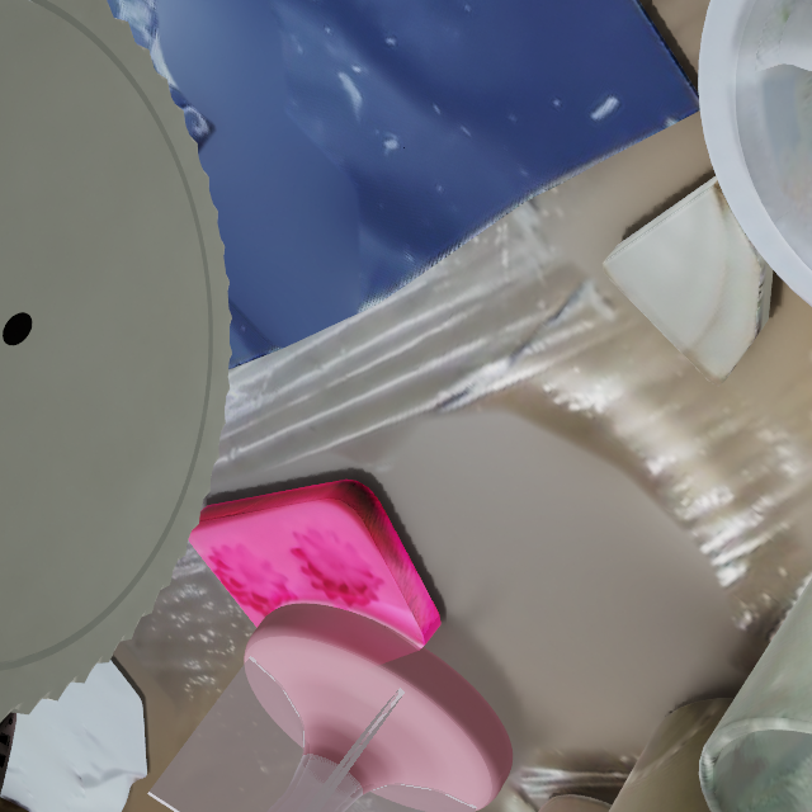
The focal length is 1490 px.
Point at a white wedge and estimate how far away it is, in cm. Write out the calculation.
Location: (664, 261)
Edges: (654, 218), (761, 330)
Size in the image = sqrt((761 - 654)**2 + (330 - 218)**2) = 155 px
Actual size ~ 3.1 cm
Depth = focal length * actual size / size in the image = 1490 * 3.1 / 155 = 29.8 cm
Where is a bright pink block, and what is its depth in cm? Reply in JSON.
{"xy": [305, 539], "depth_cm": 43.5}
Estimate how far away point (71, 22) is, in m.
0.175
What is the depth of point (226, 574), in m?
0.471
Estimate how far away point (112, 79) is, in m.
0.181
